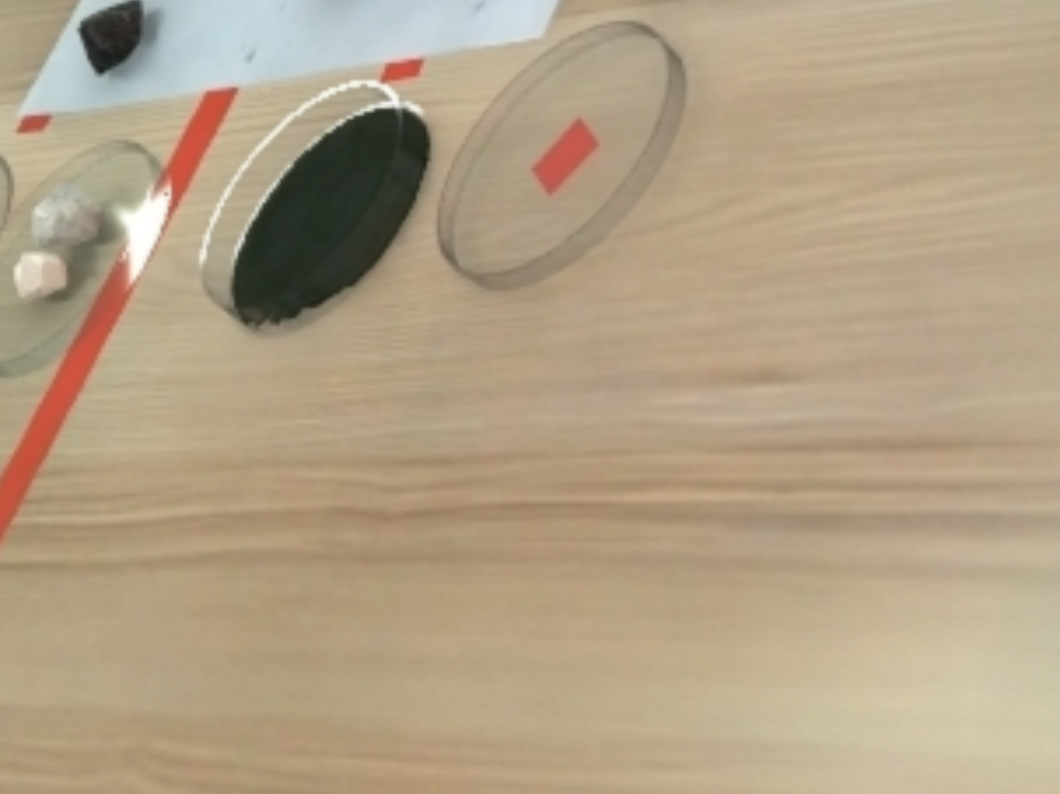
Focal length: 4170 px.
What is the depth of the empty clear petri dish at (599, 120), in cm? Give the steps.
True span ≈ 9.6 cm
Opposite edges: (451, 267), (676, 42)
Span in pixels = √((676 − 451)² + (267 − 42)²) = 318 px
Depth = focal length × true span / span in pixels = 4170 × 9.6 / 318 = 125.9 cm
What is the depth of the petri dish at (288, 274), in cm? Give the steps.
True span ≈ 8.5 cm
Opposite edges: (230, 316), (403, 101)
Span in pixels = √((403 − 230)² + (316 − 101)²) = 276 px
Depth = focal length × true span / span in pixels = 4170 × 8.5 / 276 = 128.4 cm
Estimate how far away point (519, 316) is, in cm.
120.4
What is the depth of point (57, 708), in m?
1.252
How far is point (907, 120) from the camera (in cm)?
112.8
